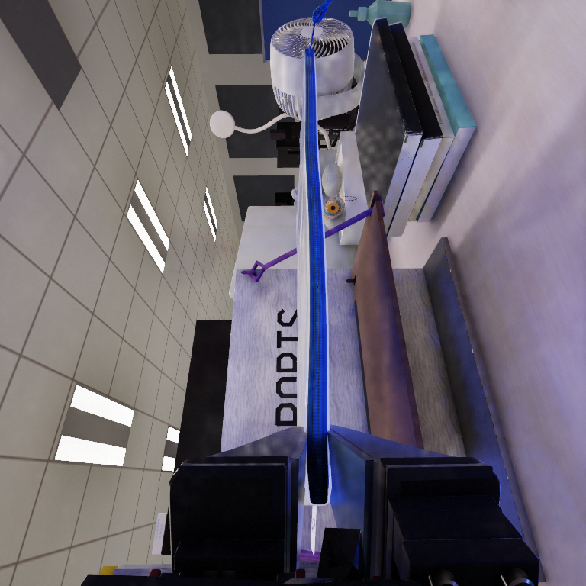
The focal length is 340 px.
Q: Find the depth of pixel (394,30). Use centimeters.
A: 55.3 centimeters
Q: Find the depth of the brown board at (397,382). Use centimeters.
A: 33.5 centimeters
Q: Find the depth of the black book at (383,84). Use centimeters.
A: 51.0 centimeters
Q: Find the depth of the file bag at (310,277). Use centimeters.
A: 16.4 centimeters
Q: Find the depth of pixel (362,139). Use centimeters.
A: 65.8 centimeters
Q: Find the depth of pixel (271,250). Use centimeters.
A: 102.8 centimeters
